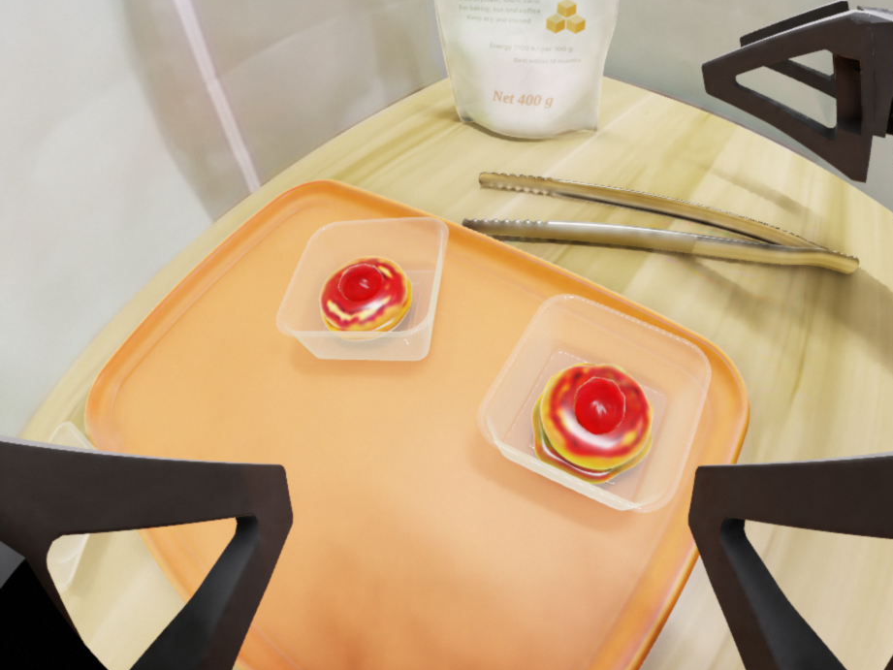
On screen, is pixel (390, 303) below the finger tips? no
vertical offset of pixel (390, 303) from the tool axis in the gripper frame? 4cm up
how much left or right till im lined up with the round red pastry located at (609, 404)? 4cm to the right
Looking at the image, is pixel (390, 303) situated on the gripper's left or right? left
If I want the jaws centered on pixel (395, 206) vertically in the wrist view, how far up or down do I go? 10cm up
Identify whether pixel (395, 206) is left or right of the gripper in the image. left
